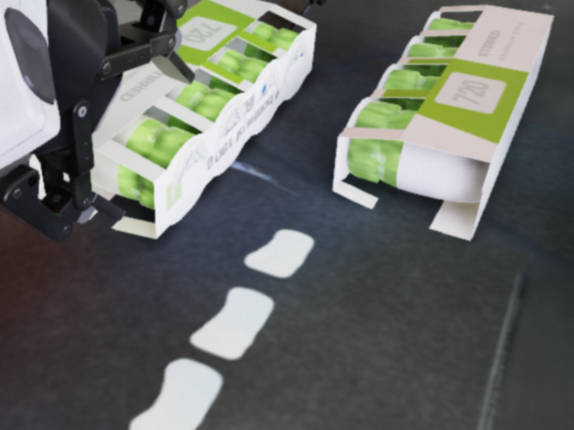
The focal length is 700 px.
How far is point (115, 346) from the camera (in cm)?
37.6
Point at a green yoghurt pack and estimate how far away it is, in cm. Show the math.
Location: (461, 113)
Opposite edges: (381, 79), (514, 133)
Apparent size = sqrt((514 - 381)**2 + (133 - 79)**2) = 144 px
Real size ~ 10.5 cm
Depth = focal length * real size / apparent size = 700 * 10.5 / 144 = 51.0 cm
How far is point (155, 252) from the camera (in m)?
0.436
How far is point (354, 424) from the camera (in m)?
0.344
